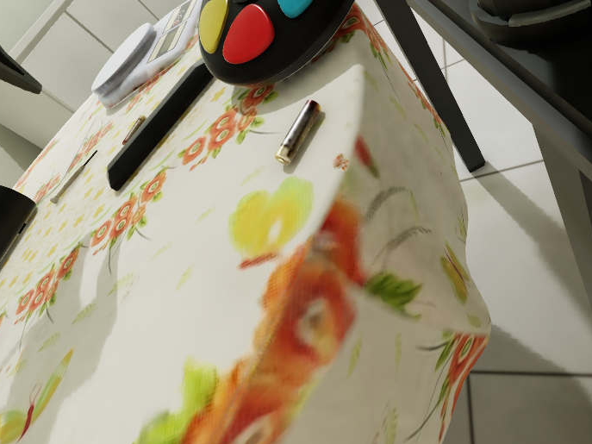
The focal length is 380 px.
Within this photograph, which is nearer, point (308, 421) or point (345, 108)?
point (308, 421)

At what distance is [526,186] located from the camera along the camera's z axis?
33.78 inches

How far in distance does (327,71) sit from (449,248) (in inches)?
6.49

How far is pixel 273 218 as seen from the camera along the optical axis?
21.0 cm

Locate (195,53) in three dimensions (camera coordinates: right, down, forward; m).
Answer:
(-0.125, -0.209, 0.470)

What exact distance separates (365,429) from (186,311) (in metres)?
0.127

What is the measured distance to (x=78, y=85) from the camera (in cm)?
166.4

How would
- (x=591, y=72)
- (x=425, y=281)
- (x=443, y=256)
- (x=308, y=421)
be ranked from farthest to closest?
1. (x=443, y=256)
2. (x=425, y=281)
3. (x=308, y=421)
4. (x=591, y=72)

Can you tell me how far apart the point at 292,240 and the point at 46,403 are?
0.212 m

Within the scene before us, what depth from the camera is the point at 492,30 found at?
0.497 feet

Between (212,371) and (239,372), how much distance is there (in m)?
0.018

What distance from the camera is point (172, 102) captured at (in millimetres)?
376

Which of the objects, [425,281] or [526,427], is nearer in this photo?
[425,281]

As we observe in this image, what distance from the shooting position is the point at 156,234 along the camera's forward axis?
286 millimetres

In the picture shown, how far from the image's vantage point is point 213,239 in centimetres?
23.6

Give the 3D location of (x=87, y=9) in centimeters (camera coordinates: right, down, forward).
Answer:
(-97.1, -99.1, 175.8)

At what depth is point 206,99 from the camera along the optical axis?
365 mm
